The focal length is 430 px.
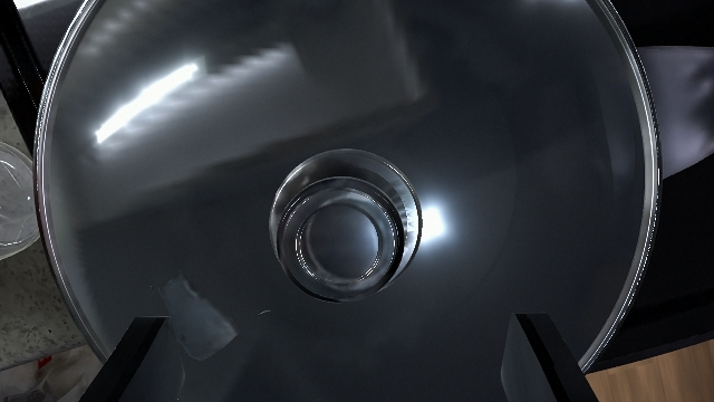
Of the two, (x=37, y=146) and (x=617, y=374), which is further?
(x=617, y=374)

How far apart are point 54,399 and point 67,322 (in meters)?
0.944

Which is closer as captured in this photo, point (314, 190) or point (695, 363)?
point (314, 190)

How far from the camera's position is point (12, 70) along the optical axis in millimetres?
239

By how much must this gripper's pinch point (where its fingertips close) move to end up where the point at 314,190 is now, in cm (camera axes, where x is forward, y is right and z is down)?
(2.8, -1.1, -3.3)

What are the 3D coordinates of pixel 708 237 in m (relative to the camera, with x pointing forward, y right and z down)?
(0.270, 0.223, 0.023)

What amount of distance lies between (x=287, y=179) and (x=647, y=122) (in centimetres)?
14.9

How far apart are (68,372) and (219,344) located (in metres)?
1.157

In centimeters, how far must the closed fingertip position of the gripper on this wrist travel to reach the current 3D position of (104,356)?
14.8

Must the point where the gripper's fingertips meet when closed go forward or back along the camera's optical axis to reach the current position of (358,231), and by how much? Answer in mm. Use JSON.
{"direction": "forward", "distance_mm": 29}

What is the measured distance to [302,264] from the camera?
141 mm

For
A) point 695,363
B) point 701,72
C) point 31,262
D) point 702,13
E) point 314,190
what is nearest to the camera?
point 314,190

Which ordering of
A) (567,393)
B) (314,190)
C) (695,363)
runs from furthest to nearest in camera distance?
1. (695,363)
2. (314,190)
3. (567,393)

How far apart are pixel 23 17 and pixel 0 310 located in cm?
22.7

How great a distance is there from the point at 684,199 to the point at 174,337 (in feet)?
0.983

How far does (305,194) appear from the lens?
0.451 ft

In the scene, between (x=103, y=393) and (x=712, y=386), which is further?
(x=712, y=386)

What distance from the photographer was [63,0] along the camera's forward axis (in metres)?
0.243

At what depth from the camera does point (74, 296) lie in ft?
0.630

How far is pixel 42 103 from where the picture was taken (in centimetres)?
17.8

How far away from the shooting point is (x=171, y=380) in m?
0.096

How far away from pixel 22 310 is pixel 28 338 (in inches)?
0.92

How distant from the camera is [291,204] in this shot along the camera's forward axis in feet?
0.454

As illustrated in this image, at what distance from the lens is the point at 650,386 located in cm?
129.2

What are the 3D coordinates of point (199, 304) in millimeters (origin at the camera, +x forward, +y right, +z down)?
(175, -65, 43)

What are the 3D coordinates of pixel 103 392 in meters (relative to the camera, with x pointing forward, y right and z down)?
(0.076, -0.045, 0.034)

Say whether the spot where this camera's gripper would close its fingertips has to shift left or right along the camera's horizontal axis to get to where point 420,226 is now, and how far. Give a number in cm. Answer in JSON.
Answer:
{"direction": "right", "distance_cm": 2.7}
